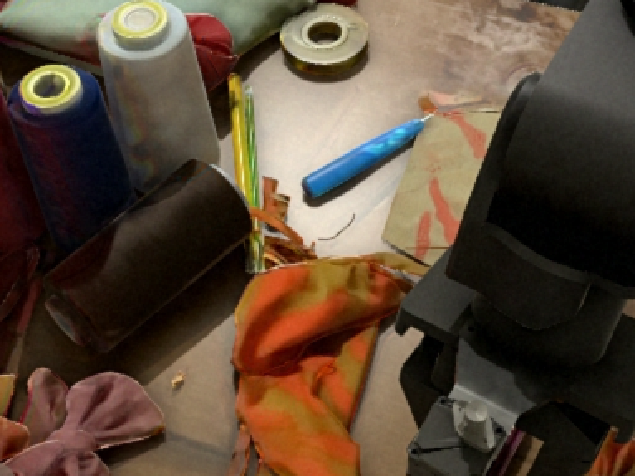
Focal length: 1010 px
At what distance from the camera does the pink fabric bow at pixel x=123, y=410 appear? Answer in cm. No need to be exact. 50cm
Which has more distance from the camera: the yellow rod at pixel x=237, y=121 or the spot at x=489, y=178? the yellow rod at pixel x=237, y=121
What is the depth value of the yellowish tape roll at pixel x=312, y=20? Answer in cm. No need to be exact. 66cm
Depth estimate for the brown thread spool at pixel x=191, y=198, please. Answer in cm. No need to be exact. 52cm
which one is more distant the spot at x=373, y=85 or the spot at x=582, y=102 the spot at x=373, y=85
